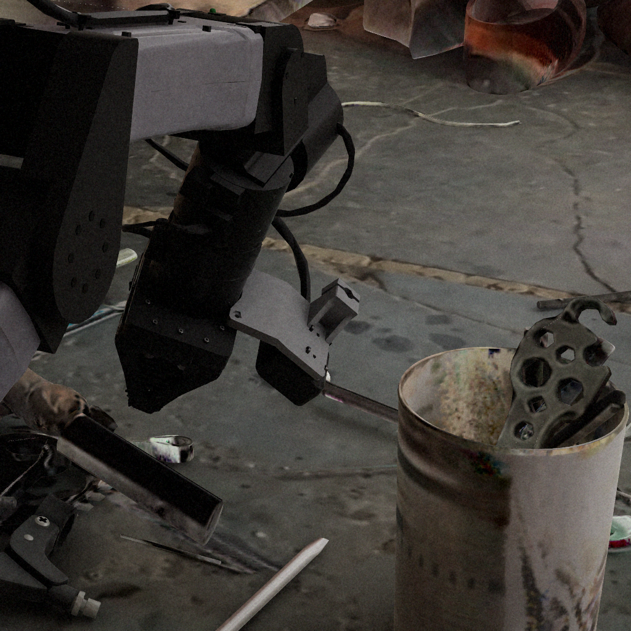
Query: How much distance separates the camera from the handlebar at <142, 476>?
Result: Roughly 1060 millimeters.
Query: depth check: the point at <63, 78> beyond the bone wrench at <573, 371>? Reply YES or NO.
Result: NO
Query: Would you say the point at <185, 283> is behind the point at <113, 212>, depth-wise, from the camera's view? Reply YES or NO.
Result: YES
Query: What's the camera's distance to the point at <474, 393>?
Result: The depth is 1020 millimeters.
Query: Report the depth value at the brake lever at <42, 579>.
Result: Its depth is about 1017 millimeters.
